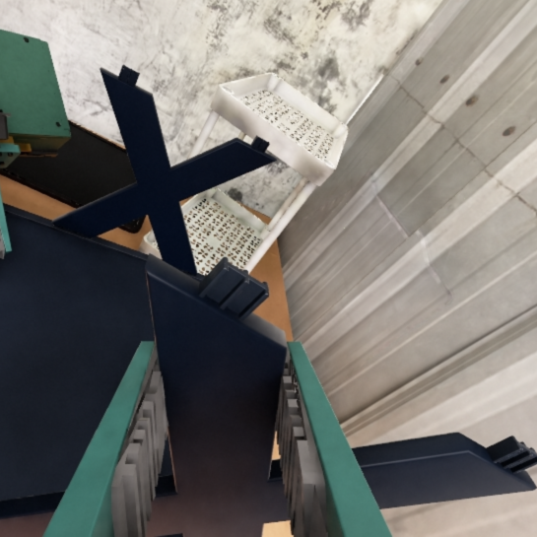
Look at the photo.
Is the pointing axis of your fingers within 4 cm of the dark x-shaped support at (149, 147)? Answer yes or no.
no
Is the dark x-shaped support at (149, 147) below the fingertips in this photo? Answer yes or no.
no
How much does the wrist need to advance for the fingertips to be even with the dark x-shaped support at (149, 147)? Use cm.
22.7
